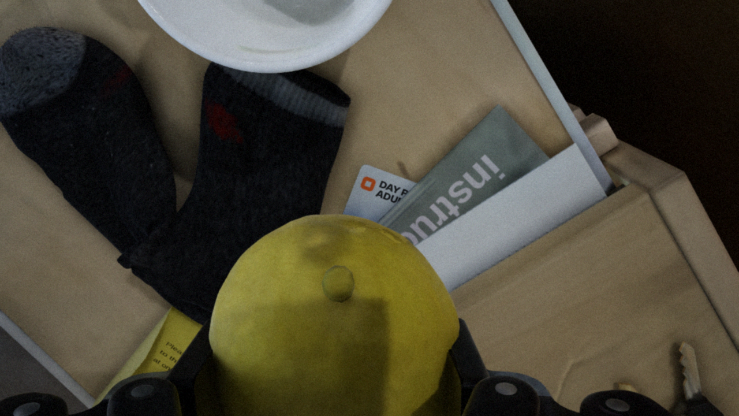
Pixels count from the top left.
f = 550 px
Depth-wise, the point at (568, 67) exceeds the point at (399, 393) by 569mm.
Depth-wise, of the point at (394, 110) and the point at (232, 331), the nearer is the point at (232, 331).
From where the picture was taken, the point at (116, 19) is about 275mm away.
The camera's distance to the keys located at (690, 408) comes out to 295mm.
The picture puts the grey-green booklet located at (458, 189) at a depth of 299mm.
The estimated distance from the point at (568, 67) to the keys located at (690, 408) is 486mm.
The camera's distance to the point at (219, 123) comes out to 271mm.
The point at (137, 191) appears at a camera distance of 280mm.
